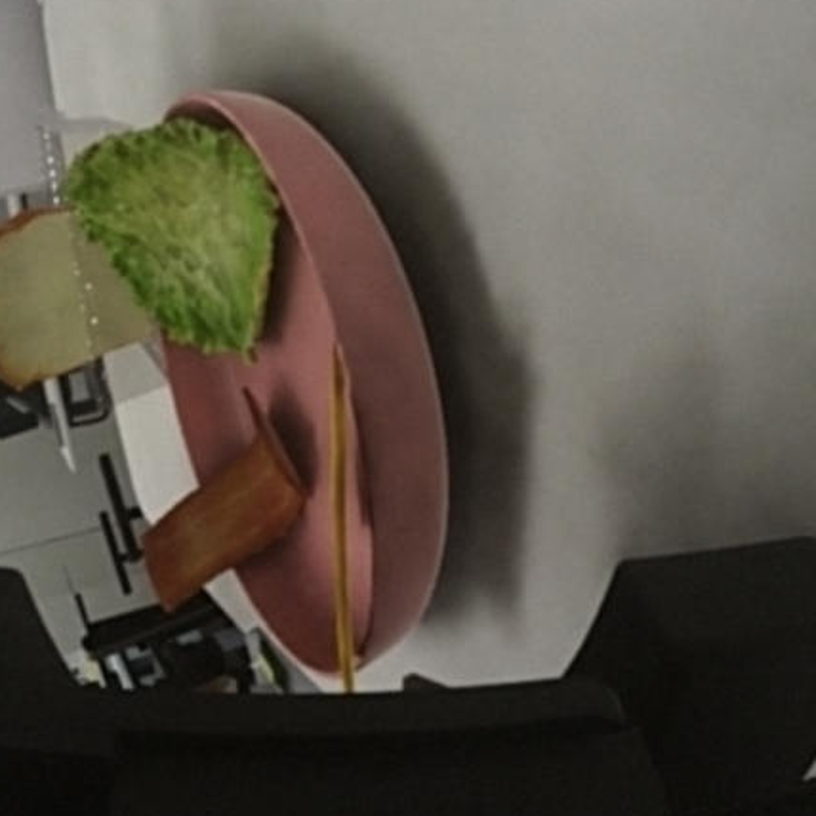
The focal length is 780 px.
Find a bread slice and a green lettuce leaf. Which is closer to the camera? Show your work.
Bread slice: at (23, 309), depth ≈ 43.3 cm
Green lettuce leaf: at (195, 262), depth ≈ 32.2 cm
Comparison: 32.2 < 43.3
Closer to the camera: green lettuce leaf
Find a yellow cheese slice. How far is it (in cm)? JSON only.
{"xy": [344, 652], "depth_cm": 18.1}
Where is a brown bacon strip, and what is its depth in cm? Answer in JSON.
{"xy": [254, 506], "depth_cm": 33.1}
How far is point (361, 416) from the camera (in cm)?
17.4
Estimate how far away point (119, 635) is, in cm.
168.1
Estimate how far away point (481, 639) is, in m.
0.212
